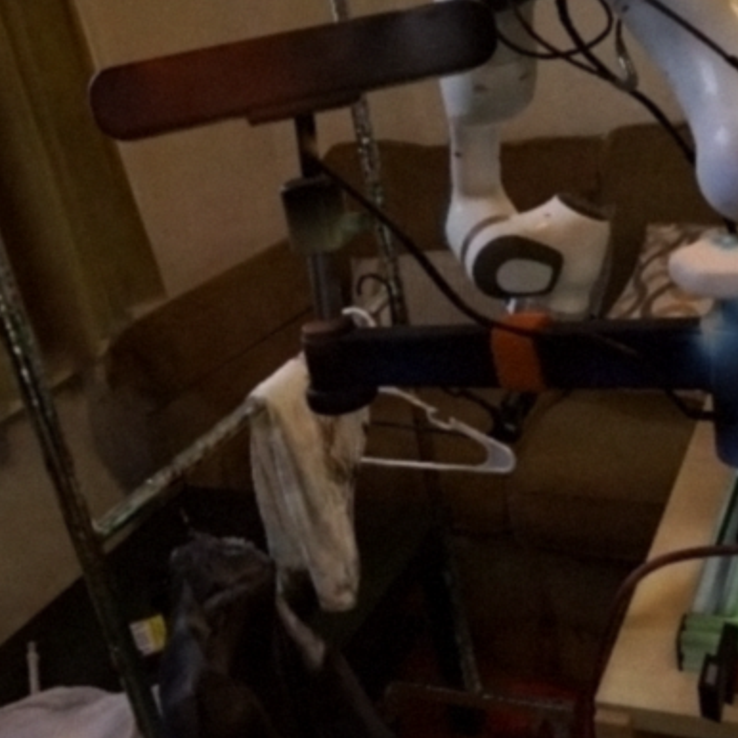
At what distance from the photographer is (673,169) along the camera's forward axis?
86.92 inches

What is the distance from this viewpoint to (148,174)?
2537 mm

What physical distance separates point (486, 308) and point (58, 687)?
118.7 centimetres

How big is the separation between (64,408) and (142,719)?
1.328m

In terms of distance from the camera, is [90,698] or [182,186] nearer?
[90,698]

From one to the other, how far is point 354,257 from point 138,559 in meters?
1.010

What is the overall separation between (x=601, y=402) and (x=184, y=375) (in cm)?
83.8

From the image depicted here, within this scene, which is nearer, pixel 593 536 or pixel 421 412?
pixel 421 412

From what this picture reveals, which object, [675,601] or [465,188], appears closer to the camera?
[675,601]

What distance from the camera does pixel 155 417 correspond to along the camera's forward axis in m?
2.189

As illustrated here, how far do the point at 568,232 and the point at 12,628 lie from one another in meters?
1.478

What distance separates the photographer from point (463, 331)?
16.10 inches

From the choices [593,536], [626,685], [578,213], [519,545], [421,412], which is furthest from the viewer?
[519,545]

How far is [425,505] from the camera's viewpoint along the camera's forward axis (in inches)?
69.73

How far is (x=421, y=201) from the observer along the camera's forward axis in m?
2.463

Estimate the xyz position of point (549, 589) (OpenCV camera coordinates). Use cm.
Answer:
(32.4, 39.6, 187.6)

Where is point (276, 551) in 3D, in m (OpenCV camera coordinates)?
(-0.121, 0.238, 1.366)

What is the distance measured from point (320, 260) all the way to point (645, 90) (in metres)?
2.293

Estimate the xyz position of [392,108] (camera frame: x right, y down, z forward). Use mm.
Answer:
(64, -702, 2841)

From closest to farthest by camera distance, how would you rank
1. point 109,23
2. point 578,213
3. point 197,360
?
point 578,213 < point 197,360 < point 109,23

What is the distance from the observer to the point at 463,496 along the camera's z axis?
1.868 metres

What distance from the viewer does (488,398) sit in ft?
7.015

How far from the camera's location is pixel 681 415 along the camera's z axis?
6.550ft
